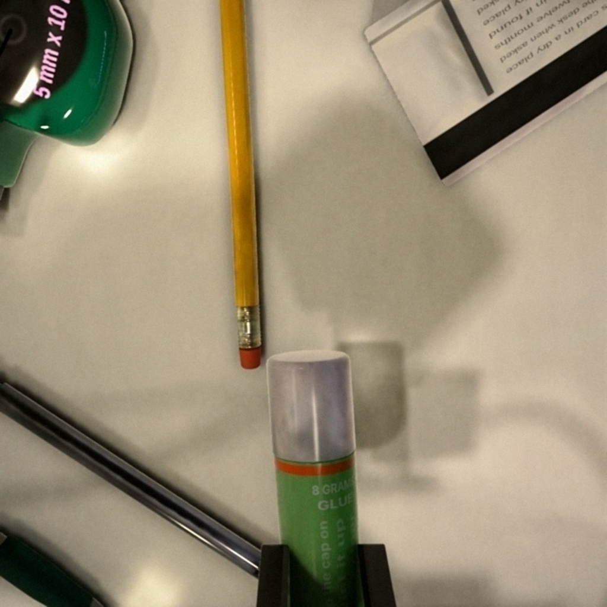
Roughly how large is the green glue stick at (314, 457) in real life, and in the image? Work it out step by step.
True size ≈ 5.8 cm
Opposite edges: (307, 350), (323, 596)
Size in the image = √((323 - 307)² + (596 - 350)²) = 247 px
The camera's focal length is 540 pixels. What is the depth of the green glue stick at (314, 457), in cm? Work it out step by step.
Distance from the camera = focal length · true size / size in the image = 540 · 5.8 / 247 = 12.7 cm
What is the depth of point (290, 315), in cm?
17.9
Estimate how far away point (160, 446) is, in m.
0.186
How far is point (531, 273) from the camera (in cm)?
17.6
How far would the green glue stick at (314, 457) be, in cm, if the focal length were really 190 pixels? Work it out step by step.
Distance from the camera = focal length · true size / size in the image = 190 · 5.8 / 247 = 4.5 cm
